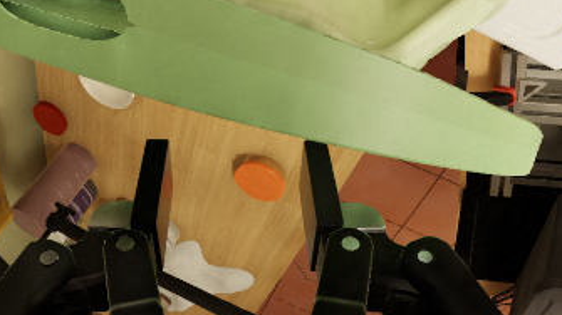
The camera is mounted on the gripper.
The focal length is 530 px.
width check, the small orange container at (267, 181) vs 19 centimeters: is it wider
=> No.
